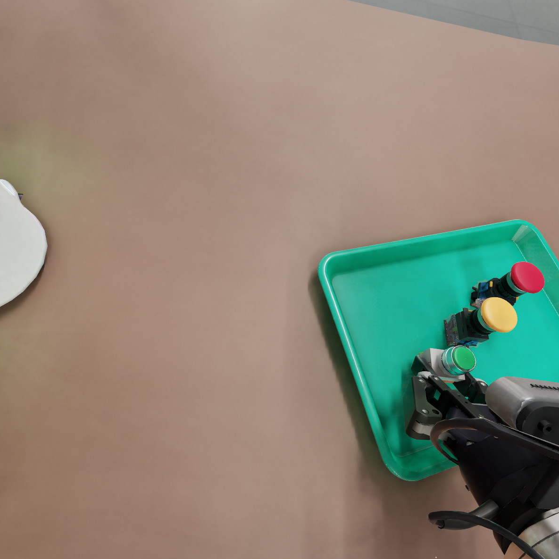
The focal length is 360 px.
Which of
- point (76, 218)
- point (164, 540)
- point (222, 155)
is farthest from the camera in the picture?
point (222, 155)

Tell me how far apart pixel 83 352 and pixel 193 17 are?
0.59m

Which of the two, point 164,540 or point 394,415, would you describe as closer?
point 164,540

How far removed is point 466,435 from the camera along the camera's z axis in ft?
0.94

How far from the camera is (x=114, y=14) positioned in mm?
589

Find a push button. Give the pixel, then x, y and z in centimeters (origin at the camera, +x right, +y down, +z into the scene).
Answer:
(463, 361), at (18.0, 8.1, 34.9)

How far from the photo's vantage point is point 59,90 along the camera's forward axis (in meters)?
0.50

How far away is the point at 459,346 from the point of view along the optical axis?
14.09 inches

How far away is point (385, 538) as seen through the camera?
1.111 ft

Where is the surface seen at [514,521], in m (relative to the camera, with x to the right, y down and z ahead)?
(0.149, 0.153, 0.224)

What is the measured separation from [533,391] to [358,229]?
1.009 ft

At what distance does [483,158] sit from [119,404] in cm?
63.5

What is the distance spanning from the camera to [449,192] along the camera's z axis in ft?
1.79

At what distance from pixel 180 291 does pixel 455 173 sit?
1.499 ft

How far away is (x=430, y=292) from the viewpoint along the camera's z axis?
46.0 centimetres

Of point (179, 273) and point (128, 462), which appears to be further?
point (179, 273)

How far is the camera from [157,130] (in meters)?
0.50

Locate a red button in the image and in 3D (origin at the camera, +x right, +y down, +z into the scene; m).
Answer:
(502, 288), at (0.261, 0.011, 0.420)

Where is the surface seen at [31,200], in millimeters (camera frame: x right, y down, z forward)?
(-297, -94, 425)
